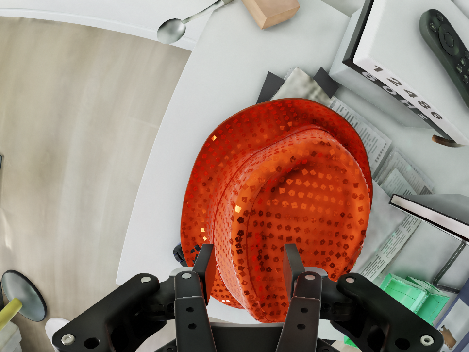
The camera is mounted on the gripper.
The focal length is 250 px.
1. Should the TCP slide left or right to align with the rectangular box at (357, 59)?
Right.
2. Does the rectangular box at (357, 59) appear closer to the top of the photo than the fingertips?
Yes.
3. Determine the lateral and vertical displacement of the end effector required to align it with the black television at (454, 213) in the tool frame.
Right by 20.4cm, then up by 1.1cm.
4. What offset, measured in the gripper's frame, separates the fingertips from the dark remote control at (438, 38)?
Right by 15.5cm, then up by 16.6cm, then forward by 1.8cm.
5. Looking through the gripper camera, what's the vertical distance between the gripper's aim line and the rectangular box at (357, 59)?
Up by 13.9cm.
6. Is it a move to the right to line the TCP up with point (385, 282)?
Yes.
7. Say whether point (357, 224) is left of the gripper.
No.
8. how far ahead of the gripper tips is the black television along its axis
Approx. 3.8cm.
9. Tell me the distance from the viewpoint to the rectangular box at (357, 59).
Approx. 17.1cm.
